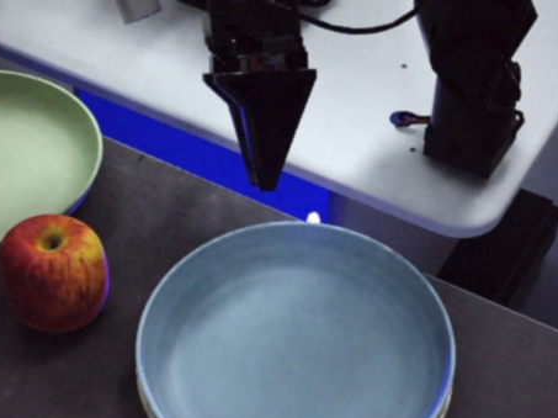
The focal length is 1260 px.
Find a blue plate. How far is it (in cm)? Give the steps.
Position in the image: (277, 350)
Endpoints: (135, 347), (455, 347)
Span in the image = 455 − 135 = 320 px
Physical span ≈ 19.9 cm
Depth = focal length × physical span / span in the image = 1260 × 19.9 / 320 = 78.4 cm
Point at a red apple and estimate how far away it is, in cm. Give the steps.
Position in the image: (64, 276)
Endpoints: (52, 214), (52, 332)
Span in the image = 332 − 214 = 118 px
Physical span ≈ 7.6 cm
Depth = focal length × physical span / span in the image = 1260 × 7.6 / 118 = 81.2 cm
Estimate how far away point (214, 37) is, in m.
0.77
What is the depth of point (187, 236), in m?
0.89
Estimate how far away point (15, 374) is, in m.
0.80
